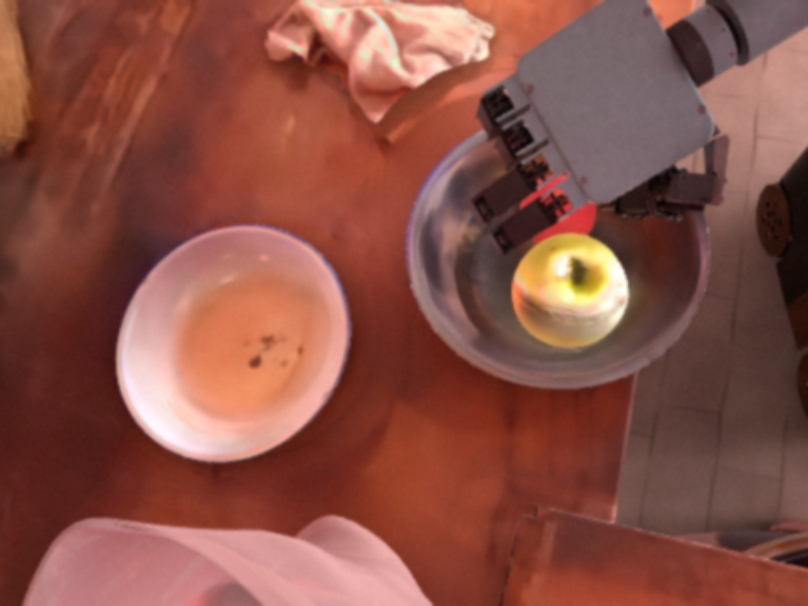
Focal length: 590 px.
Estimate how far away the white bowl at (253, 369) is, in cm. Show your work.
Real span ≈ 20.1 cm
Opposite edges: (233, 225), (233, 460)
Span in pixels = 460 − 225 = 235 px
Distance = focal length × real span / span in pixels = 590 × 20.1 / 235 = 50.5 cm
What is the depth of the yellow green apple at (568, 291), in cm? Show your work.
Real span ≈ 8.4 cm
Opposite edges: (512, 291), (627, 291)
Span in pixels = 627 − 512 = 115 px
Distance = focal length × real span / span in pixels = 590 × 8.4 / 115 = 43.1 cm
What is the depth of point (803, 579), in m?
0.372
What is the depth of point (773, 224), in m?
1.162
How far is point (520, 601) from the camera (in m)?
0.383
